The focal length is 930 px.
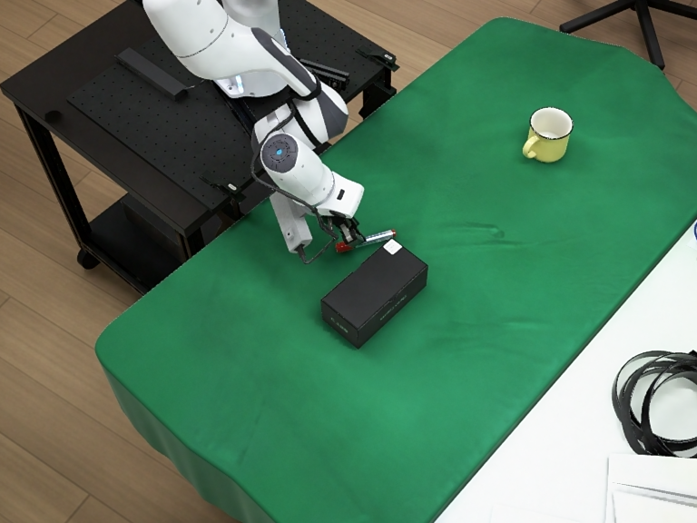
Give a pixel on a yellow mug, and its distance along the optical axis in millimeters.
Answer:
[550, 128], 2066 millimeters

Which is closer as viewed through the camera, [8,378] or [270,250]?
[270,250]

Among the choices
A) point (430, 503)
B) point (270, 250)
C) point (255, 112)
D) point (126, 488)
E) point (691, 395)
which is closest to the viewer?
point (430, 503)

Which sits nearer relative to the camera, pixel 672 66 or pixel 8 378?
pixel 8 378

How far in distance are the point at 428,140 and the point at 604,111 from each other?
1.385 ft

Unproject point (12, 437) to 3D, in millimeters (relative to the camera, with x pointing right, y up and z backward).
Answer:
(-878, -459, -2474)

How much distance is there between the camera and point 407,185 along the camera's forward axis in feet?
6.62

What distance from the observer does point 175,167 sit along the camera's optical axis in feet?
6.57

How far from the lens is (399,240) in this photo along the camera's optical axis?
1.94 meters

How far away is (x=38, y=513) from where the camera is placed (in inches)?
92.88

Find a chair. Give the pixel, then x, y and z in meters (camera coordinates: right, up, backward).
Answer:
(626, 4), at (0.978, 0.906, -3.222)

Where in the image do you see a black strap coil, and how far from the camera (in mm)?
(694,369), 1728 mm

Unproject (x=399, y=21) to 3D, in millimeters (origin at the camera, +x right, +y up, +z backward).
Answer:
(186, 869, -3354)

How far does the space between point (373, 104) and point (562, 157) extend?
1.630 feet

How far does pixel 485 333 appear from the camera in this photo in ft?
5.94

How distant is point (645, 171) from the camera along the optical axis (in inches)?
79.95

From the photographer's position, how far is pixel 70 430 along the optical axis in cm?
248.2

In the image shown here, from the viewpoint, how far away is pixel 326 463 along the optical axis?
167.2 cm

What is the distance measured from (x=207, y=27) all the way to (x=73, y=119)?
0.72 m

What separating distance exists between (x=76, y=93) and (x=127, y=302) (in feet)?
2.50
